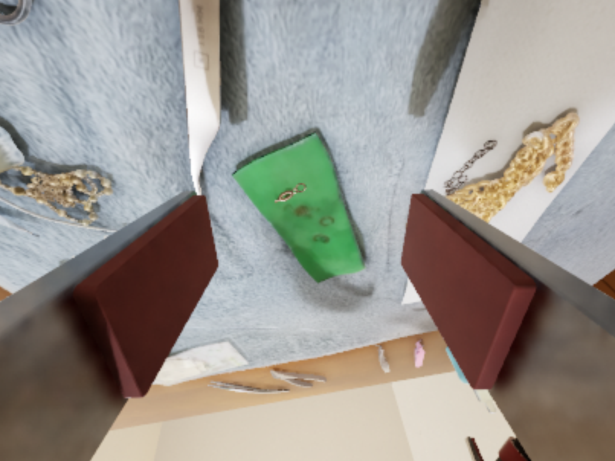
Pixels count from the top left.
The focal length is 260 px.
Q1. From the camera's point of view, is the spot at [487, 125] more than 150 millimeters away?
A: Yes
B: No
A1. B

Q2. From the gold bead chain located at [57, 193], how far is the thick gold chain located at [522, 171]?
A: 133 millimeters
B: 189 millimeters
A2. B

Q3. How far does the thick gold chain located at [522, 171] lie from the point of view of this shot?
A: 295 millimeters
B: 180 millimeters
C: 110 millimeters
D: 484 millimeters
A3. C

